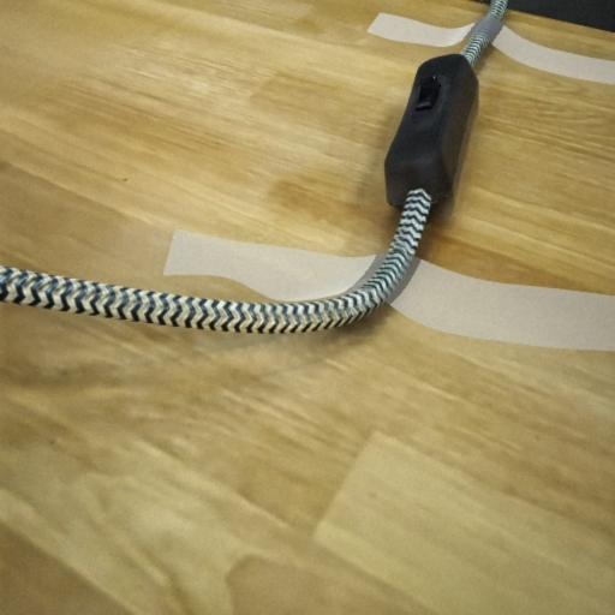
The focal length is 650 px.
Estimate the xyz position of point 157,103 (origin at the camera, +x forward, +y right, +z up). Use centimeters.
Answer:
(22.1, -5.1, 7.0)

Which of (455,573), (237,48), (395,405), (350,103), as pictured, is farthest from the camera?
(237,48)

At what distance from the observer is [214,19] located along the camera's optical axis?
0.869ft

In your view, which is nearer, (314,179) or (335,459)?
(335,459)

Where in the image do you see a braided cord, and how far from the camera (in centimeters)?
(18, 286), 11.9 centimeters

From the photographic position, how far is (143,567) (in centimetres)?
11.5

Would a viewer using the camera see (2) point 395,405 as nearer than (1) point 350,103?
Yes

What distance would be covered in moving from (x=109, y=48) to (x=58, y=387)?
0.160 meters

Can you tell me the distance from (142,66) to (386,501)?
187 millimetres

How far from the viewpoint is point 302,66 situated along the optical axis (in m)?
0.238

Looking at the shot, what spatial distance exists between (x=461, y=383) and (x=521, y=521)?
0.105 ft

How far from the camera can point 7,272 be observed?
11.9 centimetres

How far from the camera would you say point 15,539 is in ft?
0.390

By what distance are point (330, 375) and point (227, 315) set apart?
2.8 cm

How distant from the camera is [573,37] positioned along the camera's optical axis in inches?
9.87

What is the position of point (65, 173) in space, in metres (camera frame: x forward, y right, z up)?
(0.195, -0.073, 0.040)

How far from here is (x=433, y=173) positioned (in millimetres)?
166

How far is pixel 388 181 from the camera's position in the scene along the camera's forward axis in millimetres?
172
